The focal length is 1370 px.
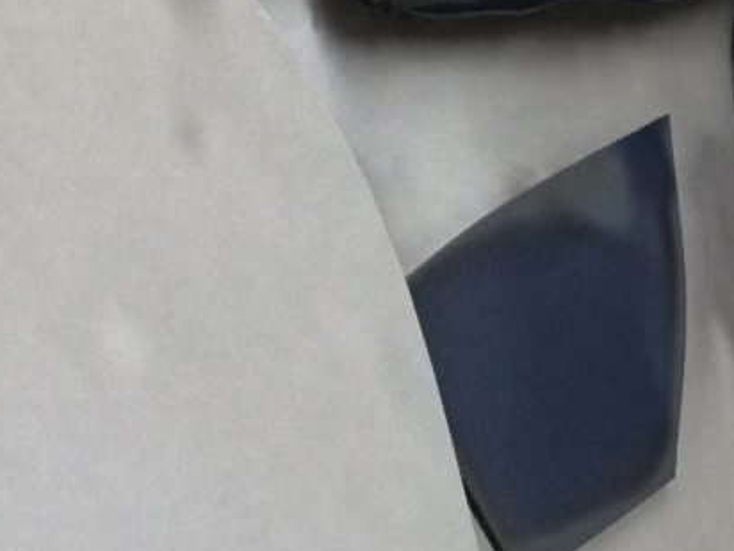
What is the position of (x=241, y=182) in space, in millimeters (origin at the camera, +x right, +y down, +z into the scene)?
(-11, -8, 115)

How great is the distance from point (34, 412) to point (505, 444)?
0.05 meters

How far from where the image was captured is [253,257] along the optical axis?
0.12m

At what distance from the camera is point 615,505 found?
0.14m

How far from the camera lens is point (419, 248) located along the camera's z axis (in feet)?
0.43

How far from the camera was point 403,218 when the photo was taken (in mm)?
132

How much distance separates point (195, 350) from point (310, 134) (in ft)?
0.07

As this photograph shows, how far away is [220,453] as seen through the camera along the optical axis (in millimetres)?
111

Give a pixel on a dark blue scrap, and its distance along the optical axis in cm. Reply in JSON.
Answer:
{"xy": [590, 316], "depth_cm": 13.6}

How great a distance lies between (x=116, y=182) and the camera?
11.0 centimetres

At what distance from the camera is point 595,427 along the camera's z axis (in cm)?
13.5

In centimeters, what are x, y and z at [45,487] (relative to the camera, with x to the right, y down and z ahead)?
(-2.5, 1.7, 10.5)

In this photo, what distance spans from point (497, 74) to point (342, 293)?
33 millimetres

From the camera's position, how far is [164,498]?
0.11 metres
